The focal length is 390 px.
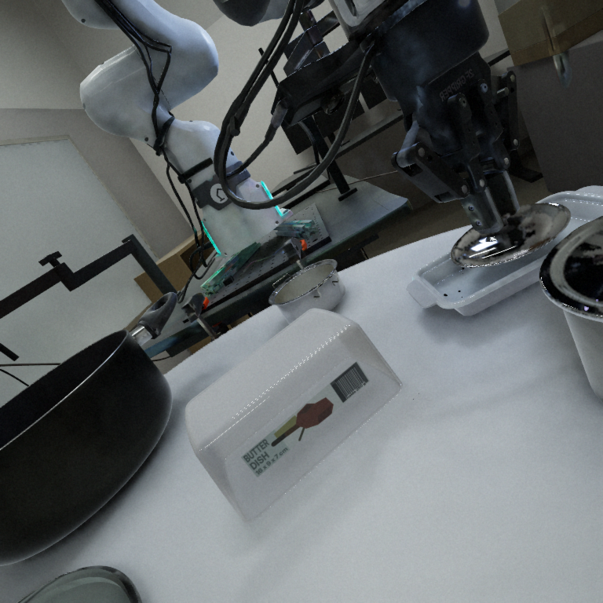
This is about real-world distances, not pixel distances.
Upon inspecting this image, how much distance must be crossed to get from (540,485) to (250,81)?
0.958 ft

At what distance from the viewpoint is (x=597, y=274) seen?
16.5 centimetres

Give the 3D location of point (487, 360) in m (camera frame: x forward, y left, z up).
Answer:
(0.257, -0.123, -0.039)

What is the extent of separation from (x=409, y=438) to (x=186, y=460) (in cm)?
21.7

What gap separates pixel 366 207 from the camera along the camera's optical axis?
2.393 ft

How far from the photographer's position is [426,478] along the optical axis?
0.207 meters

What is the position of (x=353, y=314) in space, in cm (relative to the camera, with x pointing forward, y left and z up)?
(42.4, -5.7, -1.4)

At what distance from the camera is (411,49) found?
0.248m

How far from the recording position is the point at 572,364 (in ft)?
0.716

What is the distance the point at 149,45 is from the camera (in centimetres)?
59.7

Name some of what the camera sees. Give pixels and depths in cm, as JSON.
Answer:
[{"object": "large black pot", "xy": [48, 453], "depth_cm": 31.9}, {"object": "brown box", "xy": [517, 56], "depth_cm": 172.1}, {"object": "small low steel pot", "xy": [306, 282], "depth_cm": 54.0}]

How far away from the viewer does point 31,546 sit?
32.7 centimetres

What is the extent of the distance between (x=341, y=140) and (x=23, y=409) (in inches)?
20.64

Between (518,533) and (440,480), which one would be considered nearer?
(518,533)

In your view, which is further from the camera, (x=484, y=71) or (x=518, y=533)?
(x=484, y=71)

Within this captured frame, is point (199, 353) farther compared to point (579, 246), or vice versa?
point (199, 353)

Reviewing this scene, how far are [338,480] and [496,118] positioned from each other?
0.919ft

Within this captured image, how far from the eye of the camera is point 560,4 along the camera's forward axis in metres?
1.331
